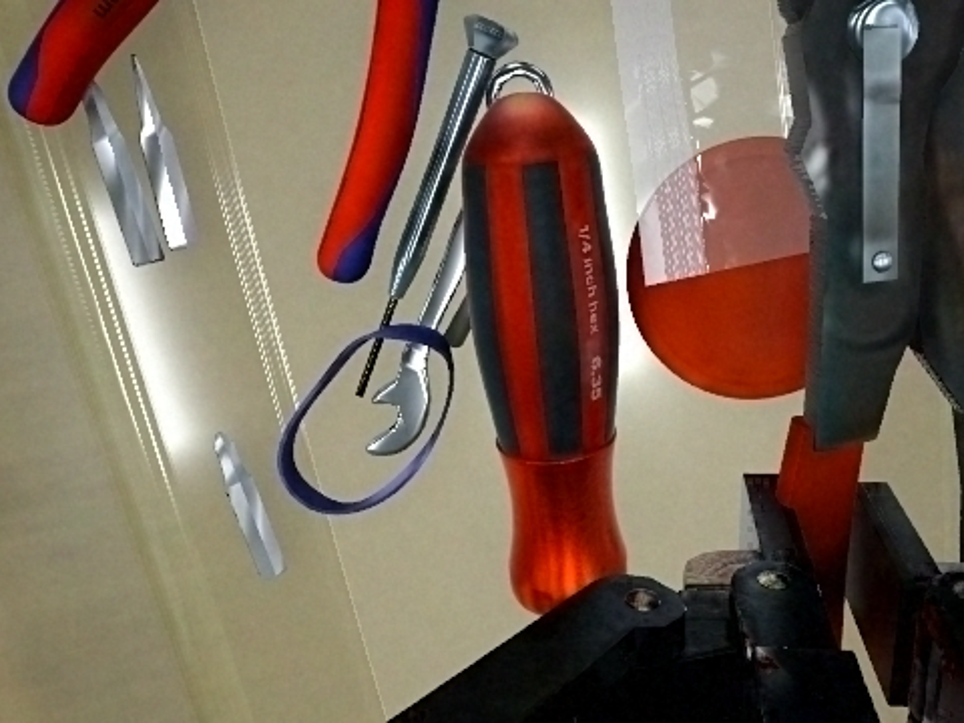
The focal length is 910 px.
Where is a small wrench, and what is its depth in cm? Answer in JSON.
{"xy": [396, 438], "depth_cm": 21.4}
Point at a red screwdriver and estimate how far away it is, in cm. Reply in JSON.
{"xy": [545, 201], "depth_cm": 16.9}
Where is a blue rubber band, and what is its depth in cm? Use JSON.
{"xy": [288, 474], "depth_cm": 21.7}
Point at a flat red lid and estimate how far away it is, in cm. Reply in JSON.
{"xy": [758, 342], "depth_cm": 20.8}
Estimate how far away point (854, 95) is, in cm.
13.0
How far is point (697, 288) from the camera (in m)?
0.203
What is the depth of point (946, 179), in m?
0.137
